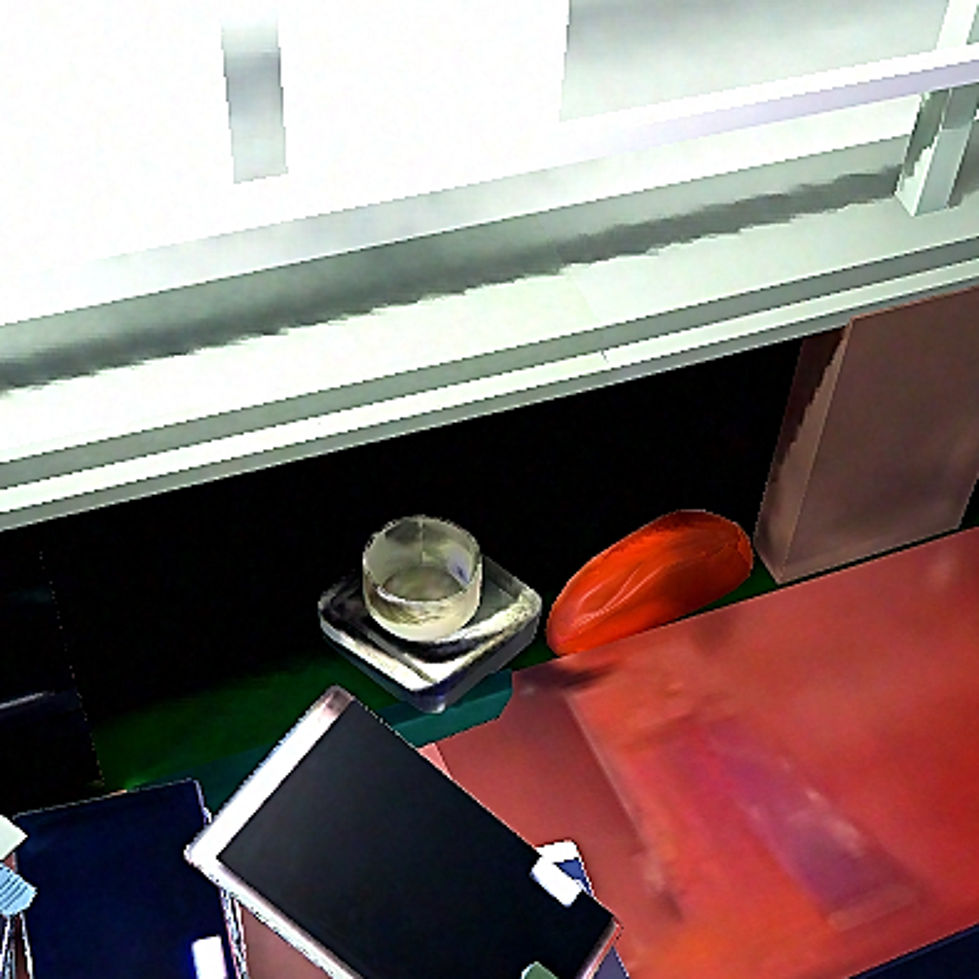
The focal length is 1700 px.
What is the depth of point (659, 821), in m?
1.629
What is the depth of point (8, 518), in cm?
127.2
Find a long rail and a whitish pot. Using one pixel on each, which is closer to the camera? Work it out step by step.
Long rail: at (321, 381), depth ≈ 135.0 cm
Whitish pot: at (406, 587), depth ≈ 171.5 cm
Depths: 135.0 < 171.5
Closer to the camera: long rail
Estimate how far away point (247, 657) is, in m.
1.698
